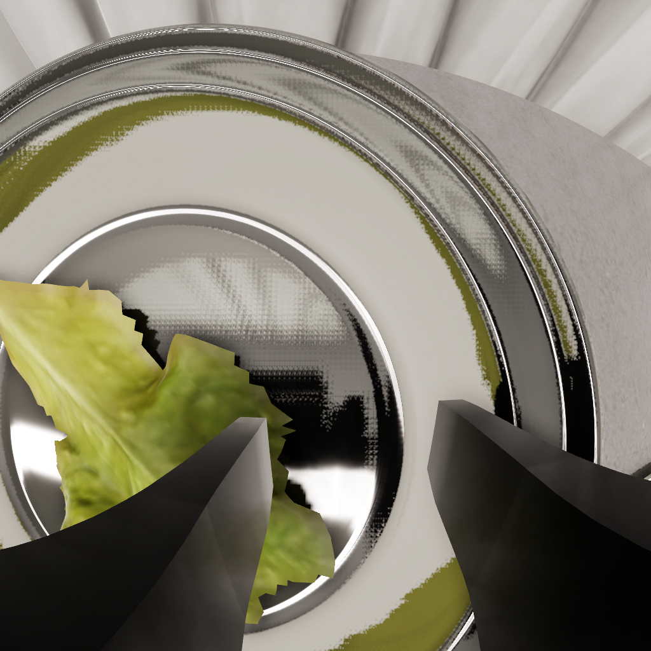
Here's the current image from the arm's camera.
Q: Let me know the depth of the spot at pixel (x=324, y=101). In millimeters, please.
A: I'd estimate 74 millimeters.
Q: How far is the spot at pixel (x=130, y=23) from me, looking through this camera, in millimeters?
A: The spot at pixel (x=130, y=23) sits about 189 millimeters away.
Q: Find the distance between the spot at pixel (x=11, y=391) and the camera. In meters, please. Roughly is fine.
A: It's 0.11 meters away.
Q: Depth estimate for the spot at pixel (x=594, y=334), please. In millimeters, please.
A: Roughly 214 millimeters.
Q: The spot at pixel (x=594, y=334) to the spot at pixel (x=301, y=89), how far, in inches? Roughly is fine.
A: My estimate is 11 inches.
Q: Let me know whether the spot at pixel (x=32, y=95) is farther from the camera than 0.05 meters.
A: Yes.
